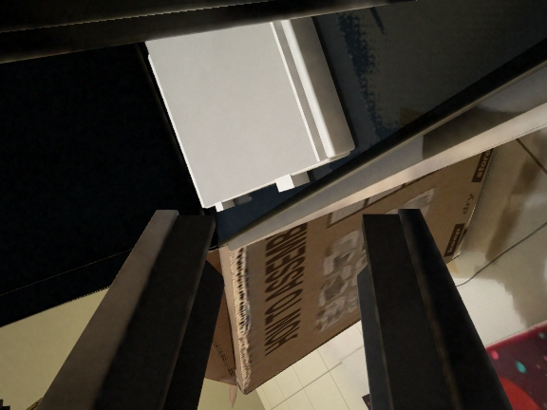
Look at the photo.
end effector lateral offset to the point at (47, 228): Left: 16.0 centimetres
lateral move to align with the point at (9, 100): Left: 18.8 centimetres
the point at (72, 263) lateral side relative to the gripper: Left
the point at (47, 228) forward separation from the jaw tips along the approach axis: 14.6 centimetres
